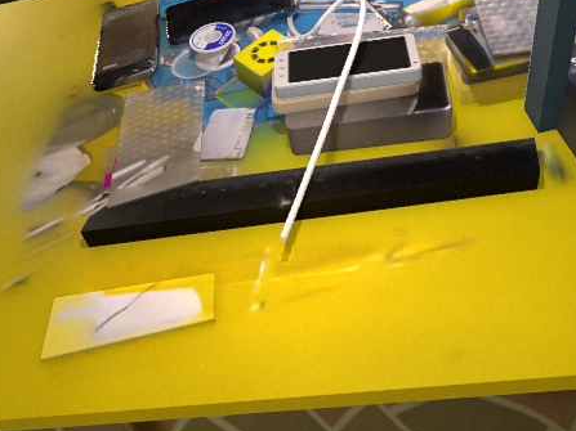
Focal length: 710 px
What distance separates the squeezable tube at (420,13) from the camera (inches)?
Roughly 31.5 inches.

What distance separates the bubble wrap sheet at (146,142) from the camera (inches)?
Roughly 29.8 inches.

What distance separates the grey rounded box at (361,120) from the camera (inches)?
Roughly 27.2 inches.

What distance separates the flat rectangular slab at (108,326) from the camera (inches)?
Roughly 24.2 inches.

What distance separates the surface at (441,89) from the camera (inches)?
Roughly 27.6 inches.

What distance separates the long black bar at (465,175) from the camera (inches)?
Roughly 25.5 inches.

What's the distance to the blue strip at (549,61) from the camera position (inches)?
Its depth is about 24.7 inches.

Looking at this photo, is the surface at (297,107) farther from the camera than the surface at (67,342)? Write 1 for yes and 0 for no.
1

